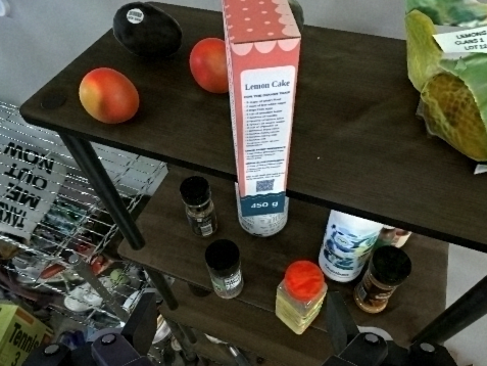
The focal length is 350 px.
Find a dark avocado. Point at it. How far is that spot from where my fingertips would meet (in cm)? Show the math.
Where the fingertips would meet: at (242, 296), depth: about 19.3 cm
Dark avocado: at (146, 19), depth: about 42.4 cm
Ahead = object depth - fingertip depth = 42.4 - 19.3 = 23.1 cm
Right of the fingertips: about -11.7 cm
Down from the fingertips: about -26.0 cm
Straight-line distance = sqrt(ahead^2 + right^2 + down^2) = sqrt(23.1^2 + (-11.7)^2 + (-26.0)^2) = 36.7 cm
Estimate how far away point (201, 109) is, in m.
0.406
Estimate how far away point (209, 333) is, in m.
0.930
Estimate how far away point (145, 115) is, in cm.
40.4
